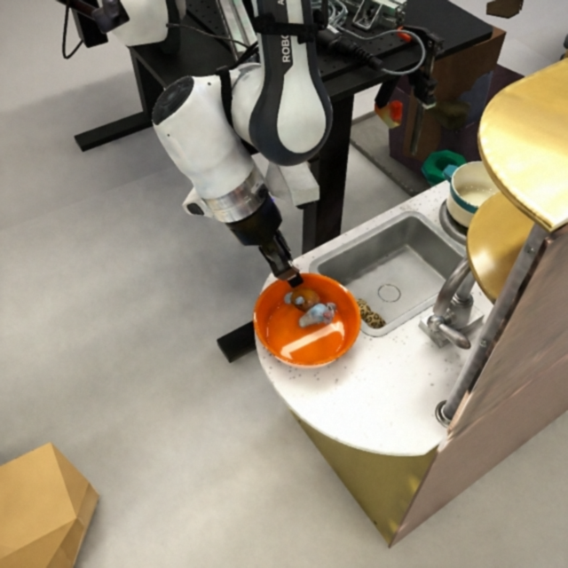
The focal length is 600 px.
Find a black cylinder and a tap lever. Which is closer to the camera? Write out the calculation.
Black cylinder: pixel (334, 36), depth ≈ 101.9 cm
Tap lever: pixel (461, 341), depth ≈ 85.4 cm
Depths: 85.4 < 101.9
Closer to the camera: tap lever
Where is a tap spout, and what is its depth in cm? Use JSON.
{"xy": [462, 277], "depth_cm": 76.5}
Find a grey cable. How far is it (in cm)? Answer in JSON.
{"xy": [341, 13], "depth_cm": 107.6}
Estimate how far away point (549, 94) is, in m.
0.608
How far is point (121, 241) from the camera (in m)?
1.811
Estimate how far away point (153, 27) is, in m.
0.971
